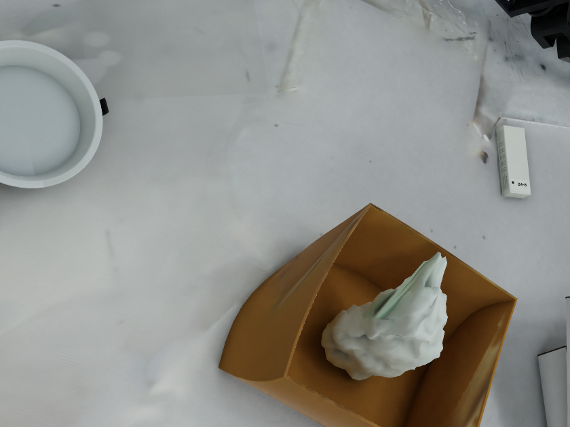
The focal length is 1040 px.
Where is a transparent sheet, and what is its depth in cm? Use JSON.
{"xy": [134, 41], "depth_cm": 119.8}
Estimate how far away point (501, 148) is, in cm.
140.6
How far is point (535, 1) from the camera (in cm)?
135.4
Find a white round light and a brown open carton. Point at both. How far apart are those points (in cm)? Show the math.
White round light: pixel (11, 133), depth: about 108.7 cm
Brown open carton: pixel (381, 308), depth: about 113.2 cm
Offset in the image plane: about 43.3 cm
Depth offset = 113.2 - 108.7 = 4.5 cm
Total distance = sqrt(offset in the image plane^2 + depth offset^2) = sqrt(43.3^2 + 4.5^2) = 43.5 cm
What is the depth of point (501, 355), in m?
1.341
